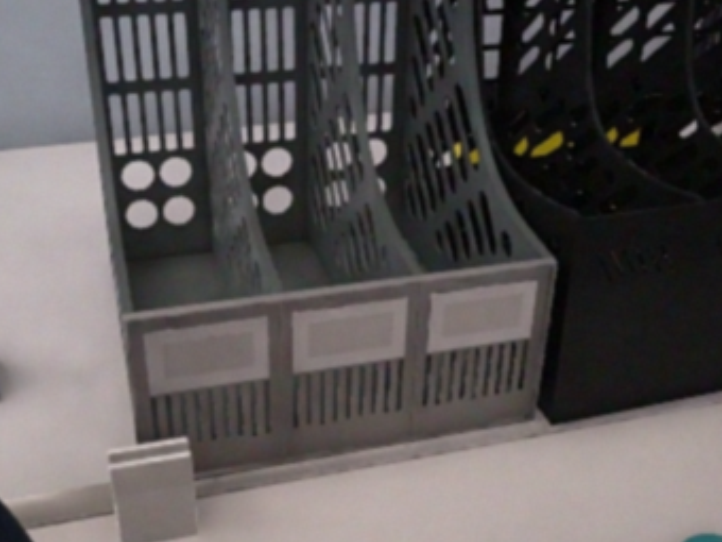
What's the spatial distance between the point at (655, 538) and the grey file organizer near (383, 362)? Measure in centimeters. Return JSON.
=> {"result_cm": 17.0}
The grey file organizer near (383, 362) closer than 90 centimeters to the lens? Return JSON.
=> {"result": true}
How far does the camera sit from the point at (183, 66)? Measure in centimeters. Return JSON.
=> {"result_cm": 91.9}
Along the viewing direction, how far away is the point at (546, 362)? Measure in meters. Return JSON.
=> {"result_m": 0.558}
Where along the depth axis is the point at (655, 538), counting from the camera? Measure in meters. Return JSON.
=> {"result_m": 0.489}
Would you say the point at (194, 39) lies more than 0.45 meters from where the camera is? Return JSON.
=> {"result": true}
